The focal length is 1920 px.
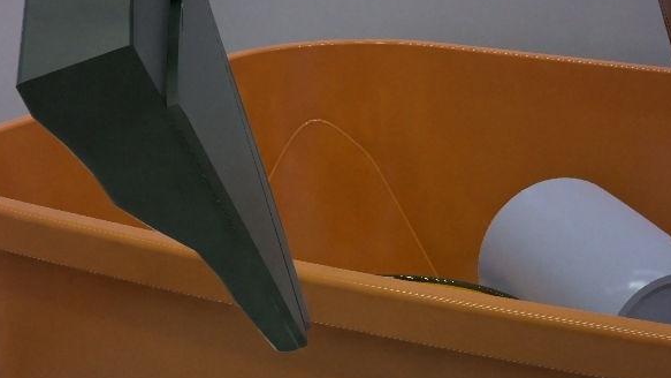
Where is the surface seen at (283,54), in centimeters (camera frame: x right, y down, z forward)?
(-2.2, -5.7, 81.8)

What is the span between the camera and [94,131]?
1.087 feet

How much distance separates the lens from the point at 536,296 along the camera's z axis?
2.296 ft

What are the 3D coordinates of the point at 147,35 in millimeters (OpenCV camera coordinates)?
(-33, -27, 334)

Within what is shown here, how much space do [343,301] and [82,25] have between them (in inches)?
8.06

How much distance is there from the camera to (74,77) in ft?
1.063

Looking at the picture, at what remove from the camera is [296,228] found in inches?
33.00

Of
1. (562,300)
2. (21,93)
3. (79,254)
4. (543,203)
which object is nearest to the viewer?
(21,93)

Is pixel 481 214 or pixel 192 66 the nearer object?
pixel 192 66

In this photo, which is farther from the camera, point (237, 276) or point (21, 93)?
point (237, 276)

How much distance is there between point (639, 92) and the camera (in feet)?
2.519

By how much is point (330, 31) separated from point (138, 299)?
14.10 inches

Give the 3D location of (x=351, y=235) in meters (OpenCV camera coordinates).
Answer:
(0.007, 0.021, 0.845)

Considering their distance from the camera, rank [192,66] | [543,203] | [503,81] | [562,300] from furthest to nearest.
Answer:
[503,81] → [543,203] → [562,300] → [192,66]

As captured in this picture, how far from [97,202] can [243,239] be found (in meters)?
0.399

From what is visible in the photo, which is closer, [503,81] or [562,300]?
[562,300]

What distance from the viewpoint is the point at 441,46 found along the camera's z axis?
814mm

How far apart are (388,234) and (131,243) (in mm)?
291

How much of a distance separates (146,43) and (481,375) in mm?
210

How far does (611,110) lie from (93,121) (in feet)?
1.550

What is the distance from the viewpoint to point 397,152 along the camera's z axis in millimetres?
834

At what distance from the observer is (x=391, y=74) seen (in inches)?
32.52

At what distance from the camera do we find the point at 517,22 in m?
0.857
